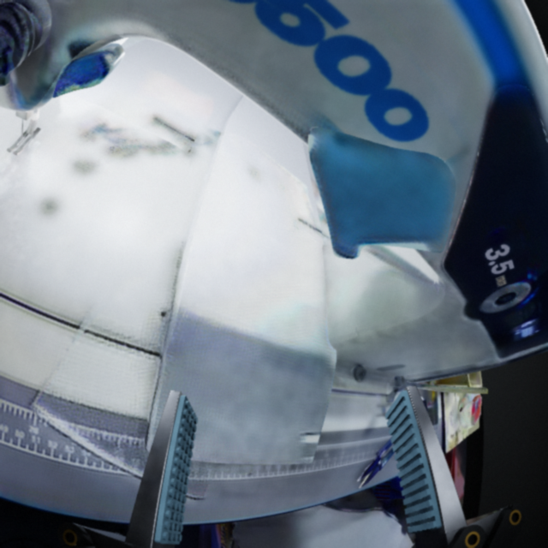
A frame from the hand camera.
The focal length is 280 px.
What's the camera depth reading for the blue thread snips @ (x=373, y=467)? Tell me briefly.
About 249 mm.
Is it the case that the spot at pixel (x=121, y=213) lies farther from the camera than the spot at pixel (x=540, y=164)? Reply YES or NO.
YES.
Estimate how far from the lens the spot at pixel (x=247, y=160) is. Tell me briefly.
Roughly 271 mm from the viewpoint.
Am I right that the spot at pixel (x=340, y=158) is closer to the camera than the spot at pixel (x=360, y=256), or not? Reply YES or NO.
YES.
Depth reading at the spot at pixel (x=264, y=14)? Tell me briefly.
The camera is 46 mm from the spot at pixel (x=264, y=14).
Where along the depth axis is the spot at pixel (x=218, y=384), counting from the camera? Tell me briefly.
That's 168 mm.
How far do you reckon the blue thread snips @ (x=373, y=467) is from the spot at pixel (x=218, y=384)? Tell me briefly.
Close to 224 mm.
